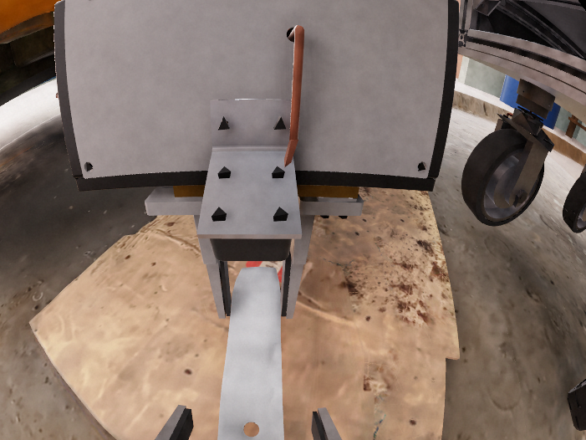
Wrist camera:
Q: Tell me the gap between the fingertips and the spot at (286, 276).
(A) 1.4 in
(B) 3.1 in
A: B
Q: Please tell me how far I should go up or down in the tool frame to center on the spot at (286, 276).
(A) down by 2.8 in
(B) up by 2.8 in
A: B
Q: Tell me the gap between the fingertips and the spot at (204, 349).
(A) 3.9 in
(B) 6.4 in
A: A
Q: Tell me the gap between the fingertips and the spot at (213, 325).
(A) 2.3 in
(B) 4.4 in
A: B
